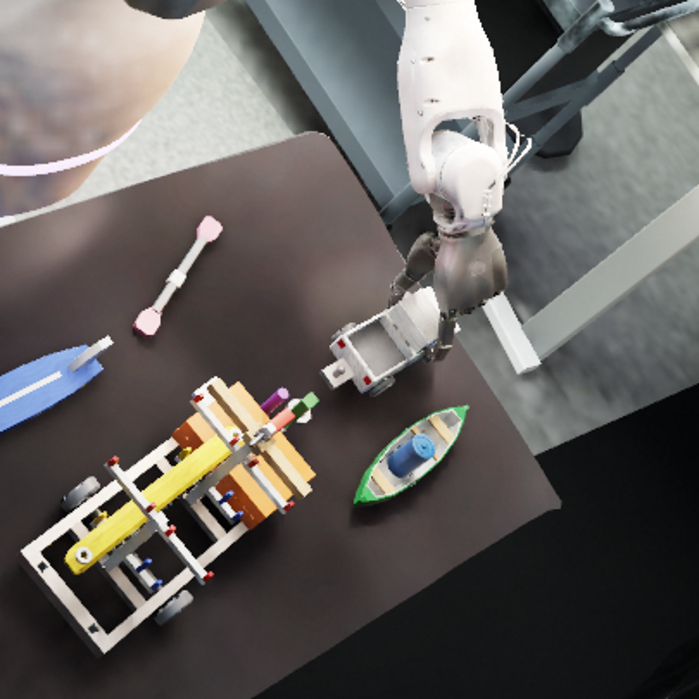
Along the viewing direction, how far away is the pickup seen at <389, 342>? 2.12m
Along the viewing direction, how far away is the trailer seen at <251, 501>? 1.88m
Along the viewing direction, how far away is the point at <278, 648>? 1.90m
